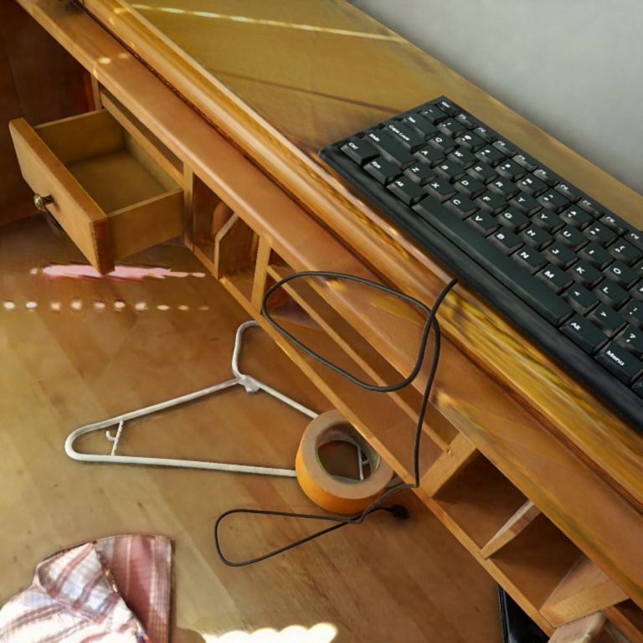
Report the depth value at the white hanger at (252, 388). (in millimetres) Relative to the camera, the white hanger at (252, 388) sits at a depth of 756 mm.
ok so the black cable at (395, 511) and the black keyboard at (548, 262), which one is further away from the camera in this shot Of the black cable at (395, 511) and the black keyboard at (548, 262), the one farther from the camera is the black cable.
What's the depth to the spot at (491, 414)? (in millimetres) Judging by eye, the spot at (491, 414) is 353 mm from the camera.
